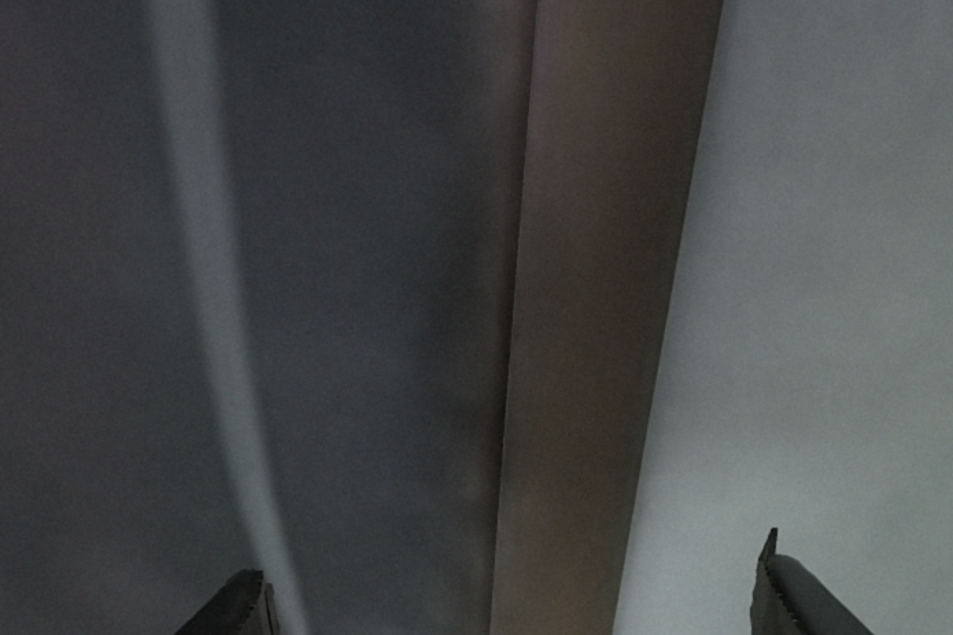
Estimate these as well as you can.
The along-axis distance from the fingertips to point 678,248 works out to 1.7 in.
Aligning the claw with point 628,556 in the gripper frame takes 0.9 in to the right and 2.2 in down.
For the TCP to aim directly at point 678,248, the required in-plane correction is 1.0 in to the right and 1.0 in up.
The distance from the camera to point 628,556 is 7.1 in.
